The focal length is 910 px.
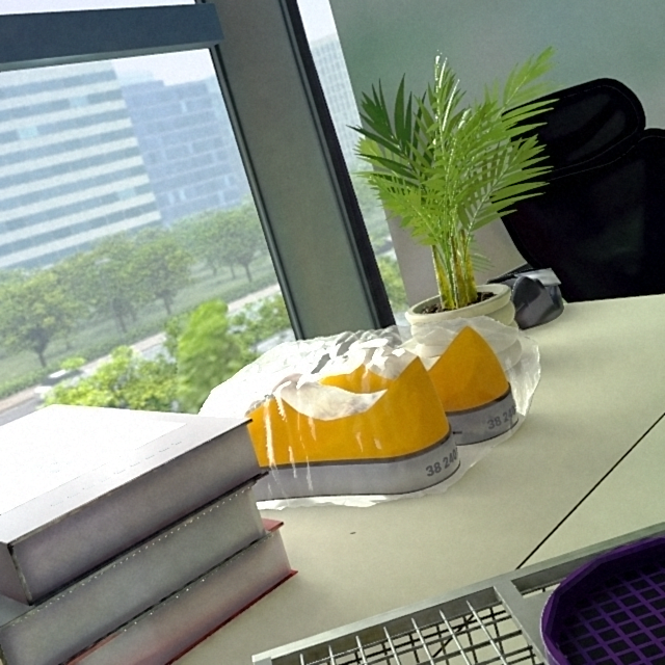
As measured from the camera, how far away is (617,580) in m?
0.267

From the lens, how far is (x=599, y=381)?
757 mm

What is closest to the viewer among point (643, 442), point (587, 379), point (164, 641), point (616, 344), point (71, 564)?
point (71, 564)

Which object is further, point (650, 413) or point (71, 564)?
point (650, 413)

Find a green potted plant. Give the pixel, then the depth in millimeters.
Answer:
(498, 298), 840 millimeters

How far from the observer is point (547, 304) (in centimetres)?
99.0

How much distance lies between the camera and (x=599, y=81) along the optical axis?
58.61 inches

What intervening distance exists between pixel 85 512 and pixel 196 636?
0.335ft

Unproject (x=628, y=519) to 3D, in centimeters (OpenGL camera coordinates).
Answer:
(16.8, -10.6, -51.5)

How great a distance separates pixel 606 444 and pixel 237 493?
0.264 meters

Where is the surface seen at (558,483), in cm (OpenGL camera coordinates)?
(14.6, -9.8, -58.6)

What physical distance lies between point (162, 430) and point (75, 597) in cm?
13.0

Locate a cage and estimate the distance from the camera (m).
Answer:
(617, 614), 0.250 m

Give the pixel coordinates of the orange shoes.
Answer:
[364,393]

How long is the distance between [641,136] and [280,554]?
1.188 m

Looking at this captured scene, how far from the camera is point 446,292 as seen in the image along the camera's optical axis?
87.2 cm

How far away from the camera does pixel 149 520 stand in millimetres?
498

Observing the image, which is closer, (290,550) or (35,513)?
(35,513)

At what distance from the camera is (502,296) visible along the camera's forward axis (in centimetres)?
84.4

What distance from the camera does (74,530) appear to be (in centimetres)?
46.9

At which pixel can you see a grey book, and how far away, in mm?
[191,547], 511 mm
